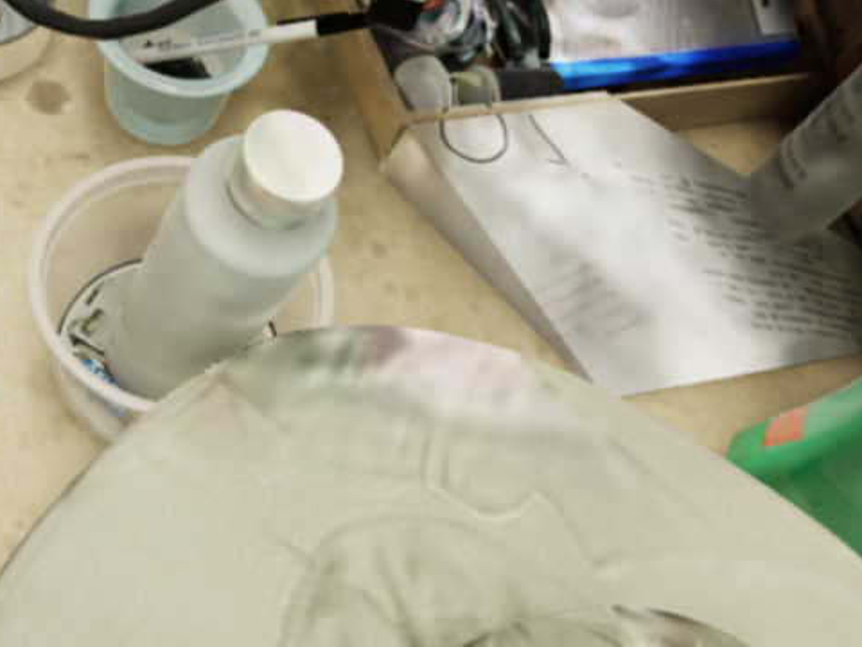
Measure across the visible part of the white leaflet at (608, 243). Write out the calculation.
Actual size ≈ 25.0 cm
Endpoints: (414, 124), (804, 364)
Apparent size = √((804 - 414)² + (364 - 124)²) = 458 px
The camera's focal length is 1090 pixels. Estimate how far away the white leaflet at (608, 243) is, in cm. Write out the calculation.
Depth = focal length × actual size / apparent size = 1090 × 25.0 / 458 = 59.5 cm
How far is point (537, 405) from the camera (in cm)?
42.0
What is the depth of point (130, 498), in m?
0.37
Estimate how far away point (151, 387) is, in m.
0.44
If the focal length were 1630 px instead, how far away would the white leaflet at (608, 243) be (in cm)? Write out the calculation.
Depth = focal length × actual size / apparent size = 1630 × 25.0 / 458 = 89.0 cm
